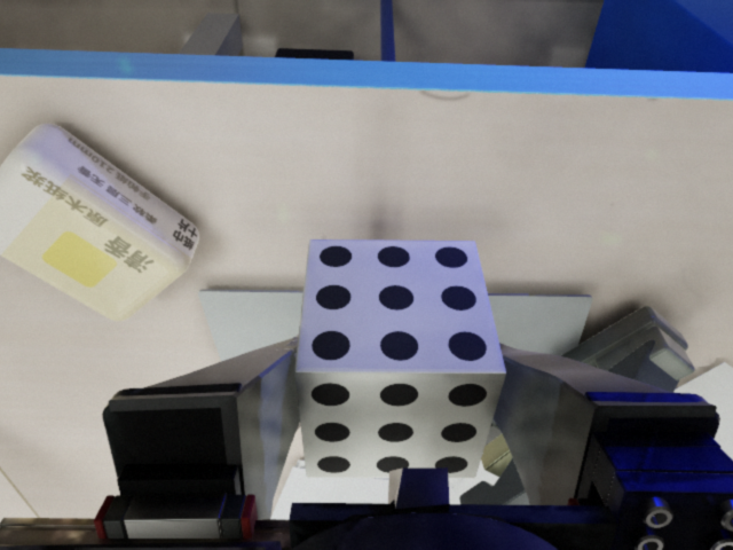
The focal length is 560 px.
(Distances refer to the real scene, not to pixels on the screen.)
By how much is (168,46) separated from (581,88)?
0.890 meters

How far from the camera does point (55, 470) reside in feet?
1.215

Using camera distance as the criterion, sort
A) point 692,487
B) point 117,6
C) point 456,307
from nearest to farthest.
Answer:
point 692,487, point 456,307, point 117,6

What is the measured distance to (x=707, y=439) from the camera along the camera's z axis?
0.370 feet

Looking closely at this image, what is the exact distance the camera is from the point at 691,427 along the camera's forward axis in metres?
0.115

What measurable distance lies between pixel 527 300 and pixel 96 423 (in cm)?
25.8

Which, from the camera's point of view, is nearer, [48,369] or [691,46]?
[48,369]

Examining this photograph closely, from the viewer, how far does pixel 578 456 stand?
0.394 feet

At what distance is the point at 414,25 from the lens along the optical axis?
89.8 centimetres

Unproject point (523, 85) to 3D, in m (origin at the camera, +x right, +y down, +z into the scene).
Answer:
(0.055, -0.067, 0.197)

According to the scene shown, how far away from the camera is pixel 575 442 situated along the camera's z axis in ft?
0.398

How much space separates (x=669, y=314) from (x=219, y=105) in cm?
22.0

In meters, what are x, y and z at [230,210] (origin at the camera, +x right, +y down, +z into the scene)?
(-0.055, -0.026, 0.228)

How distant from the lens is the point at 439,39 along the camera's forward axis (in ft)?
2.990

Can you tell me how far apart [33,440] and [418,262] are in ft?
0.975

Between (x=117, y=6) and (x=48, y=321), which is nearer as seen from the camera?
(x=48, y=321)

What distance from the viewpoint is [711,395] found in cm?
29.9

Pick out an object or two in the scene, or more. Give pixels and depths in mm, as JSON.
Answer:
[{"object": "white dotted cube", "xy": [394, 385], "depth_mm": 151}]
